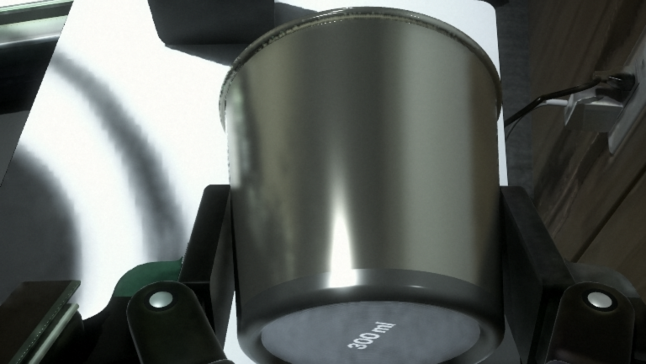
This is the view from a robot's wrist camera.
Input: Which has the larger depth value, point (611, 259) or point (437, 129)?
Output: Point (611, 259) sits farther back.
Input: What's the depth to the steel cup at (404, 201)?
Output: Roughly 4.7 inches from the viewpoint.
Input: what is the distance from camera to point (105, 256) minus the distance to point (323, 219)
Output: Estimated 4.7 inches.
Input: Point (258, 210) — depth?
Output: I'd say 5.1 inches.
Input: Check whether point (128, 249) lies at a greater depth than point (569, 205). Return a boolean.
Output: false
